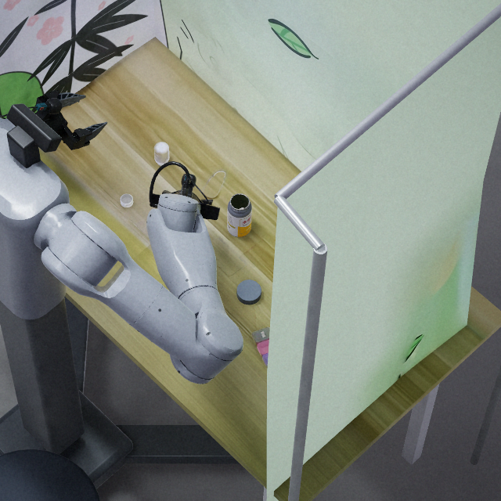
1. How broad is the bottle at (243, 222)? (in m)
0.05 m
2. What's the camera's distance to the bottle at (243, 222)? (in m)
3.58 m
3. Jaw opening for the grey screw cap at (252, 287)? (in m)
0.05 m
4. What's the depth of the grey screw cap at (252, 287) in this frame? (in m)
3.55 m
